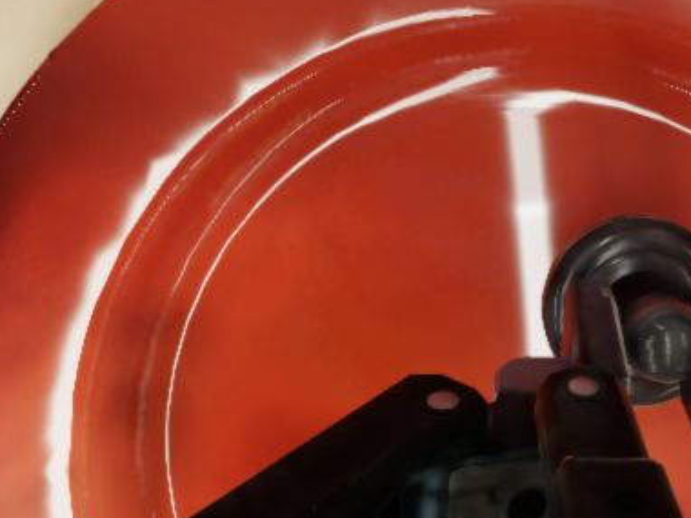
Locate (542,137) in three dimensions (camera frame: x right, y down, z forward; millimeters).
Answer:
(44, -27, 202)

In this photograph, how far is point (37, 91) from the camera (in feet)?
0.640

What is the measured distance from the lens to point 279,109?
0.658 feet

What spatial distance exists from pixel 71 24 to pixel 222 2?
4.4 cm

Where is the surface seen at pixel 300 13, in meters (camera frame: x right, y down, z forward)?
(-0.009, -0.051, 0.192)

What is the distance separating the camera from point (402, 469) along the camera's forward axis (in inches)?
4.17

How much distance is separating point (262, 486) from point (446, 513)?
27 millimetres

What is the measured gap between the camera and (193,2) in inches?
7.55

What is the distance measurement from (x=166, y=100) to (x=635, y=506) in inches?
5.45

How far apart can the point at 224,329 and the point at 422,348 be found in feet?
0.146

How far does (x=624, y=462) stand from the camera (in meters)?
0.096

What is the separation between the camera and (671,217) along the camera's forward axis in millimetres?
199

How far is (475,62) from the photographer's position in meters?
0.200

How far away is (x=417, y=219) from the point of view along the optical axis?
0.206m

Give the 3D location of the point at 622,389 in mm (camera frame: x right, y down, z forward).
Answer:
(36, 17, 117)

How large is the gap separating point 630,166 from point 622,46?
0.027 metres

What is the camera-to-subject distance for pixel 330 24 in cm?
19.3
